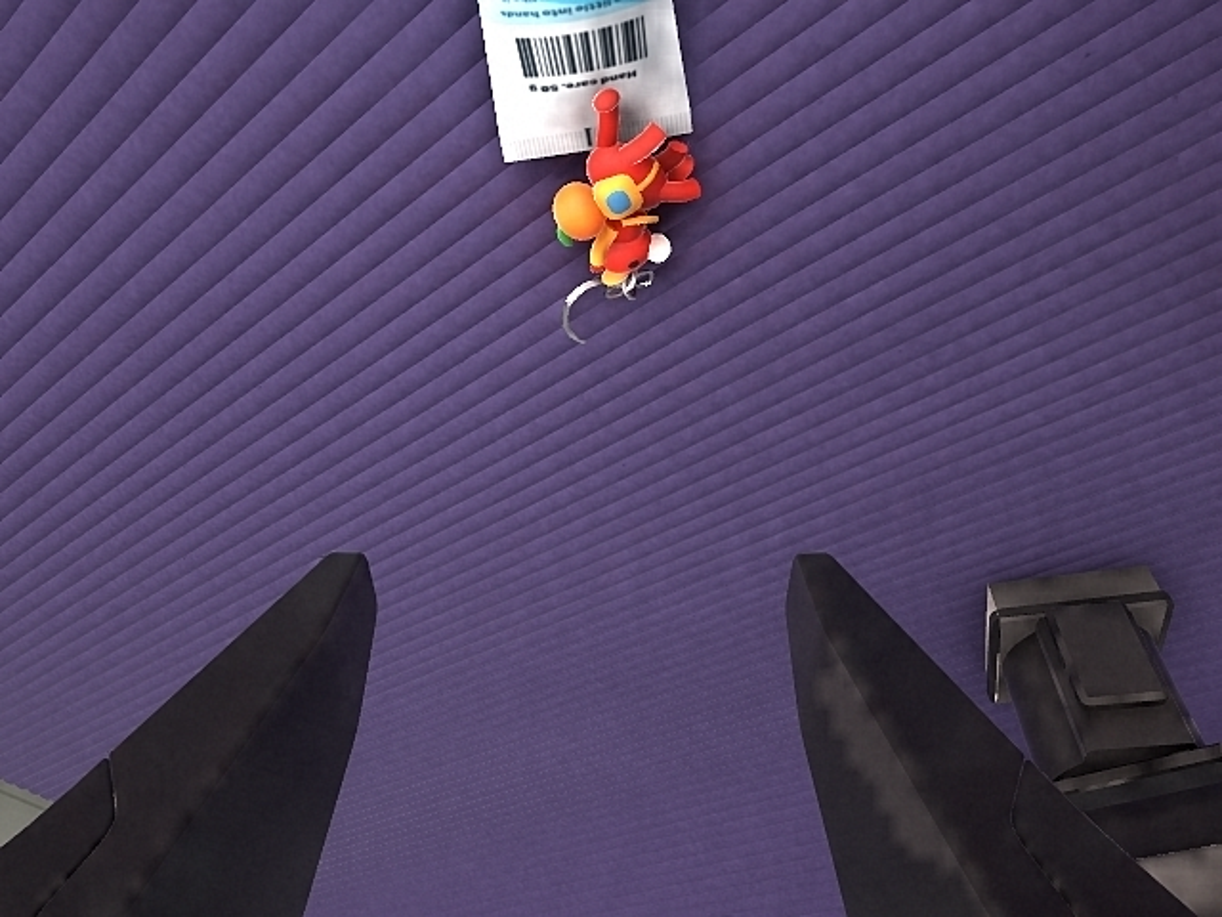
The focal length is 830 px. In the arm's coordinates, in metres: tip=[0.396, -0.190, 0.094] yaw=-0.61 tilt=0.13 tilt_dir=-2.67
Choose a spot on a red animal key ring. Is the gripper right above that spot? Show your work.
Red animal key ring: pixel (644, 182)
Where the gripper would land: (631, 120)
Error right in the picture ≈ 0.004 m
Error up in the picture ≈ -0.012 m
Picture right, in the arm's axes = (cos(yaw), sin(yaw)) = (cos(-0.61), sin(-0.61)) = (0.820, -0.573)
Picture up, in the arm's axes = (-sin(yaw), cos(yaw)) = (0.573, 0.820)
Move = error right × picture right + error up × picture up = 0.004 × (0.820, -0.573) + (-0.012) × (0.573, 0.820) = (-0.004, -0.012) m
Target = tip + move = (0.396, -0.190) + (-0.004, -0.012) = (0.392, -0.202) m
Distance to move = √((-0.004)² + (-0.012)²) = 0.013 m
Lined up (within 0.02 m)? 0.013 < 0.02, so yes
